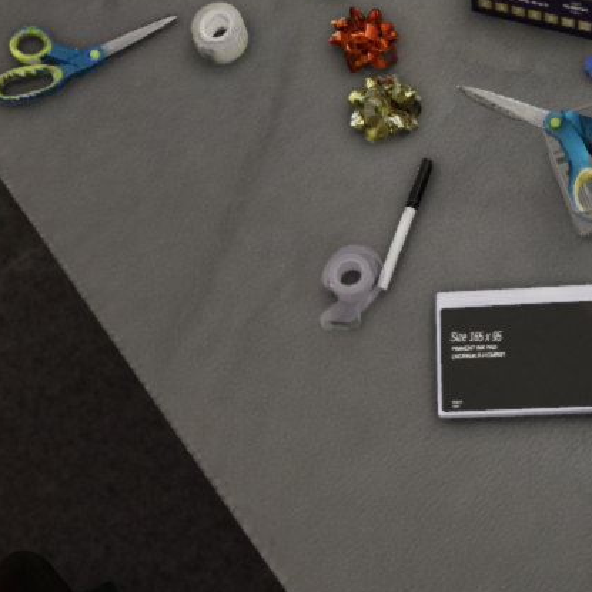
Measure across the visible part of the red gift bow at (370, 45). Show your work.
Actual size ≈ 6.3 cm
Opposite edges: (349, 16), (385, 67)
Apparent size = √((385 − 349)² + (67 − 16)²) = 62 px
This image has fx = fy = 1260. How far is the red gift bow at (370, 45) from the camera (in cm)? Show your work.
Distance from the camera = focal length × actual size ÷ apparent size = 1260 × 6.3 ÷ 62 = 128.0 cm
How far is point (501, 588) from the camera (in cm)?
110.0
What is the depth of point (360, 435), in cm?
115.8
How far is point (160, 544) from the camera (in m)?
1.916
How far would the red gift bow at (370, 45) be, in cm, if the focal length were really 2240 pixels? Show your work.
Distance from the camera = focal length × actual size ÷ apparent size = 2240 × 6.3 ÷ 62 = 227.6 cm
